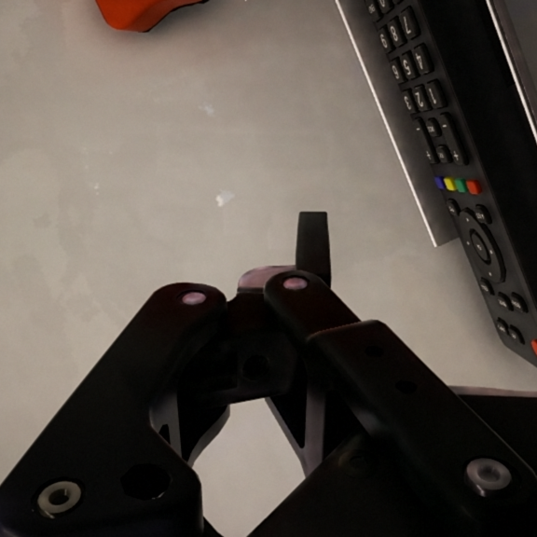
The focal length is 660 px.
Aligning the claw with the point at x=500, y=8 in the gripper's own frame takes 2.0 centimetres right and 5.2 centimetres up.
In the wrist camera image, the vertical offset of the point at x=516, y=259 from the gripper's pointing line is 1.9 centimetres down.
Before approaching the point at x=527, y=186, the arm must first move 3.3 centimetres right and 0.2 centimetres up.
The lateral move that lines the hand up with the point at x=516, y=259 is 3.1 centimetres right.
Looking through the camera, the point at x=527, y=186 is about 20.1 centimetres away.
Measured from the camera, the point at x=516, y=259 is 20.5 centimetres away.
